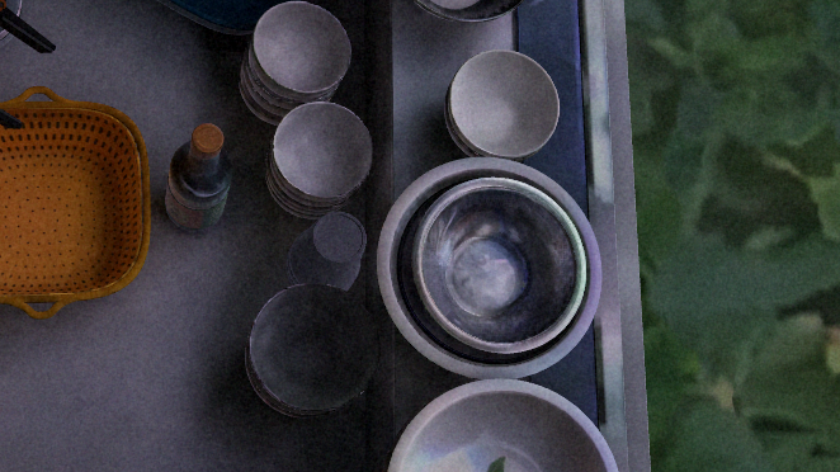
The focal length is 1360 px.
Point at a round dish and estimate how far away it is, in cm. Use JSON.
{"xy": [312, 326], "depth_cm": 151.0}
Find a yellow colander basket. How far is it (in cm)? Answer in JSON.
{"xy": [65, 223], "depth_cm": 153.8}
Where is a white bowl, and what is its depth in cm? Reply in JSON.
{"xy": [510, 103], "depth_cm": 146.0}
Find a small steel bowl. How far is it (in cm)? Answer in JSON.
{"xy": [496, 230], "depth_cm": 141.0}
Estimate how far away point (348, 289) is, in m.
1.58
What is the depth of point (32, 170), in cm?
154.6
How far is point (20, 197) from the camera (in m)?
1.54
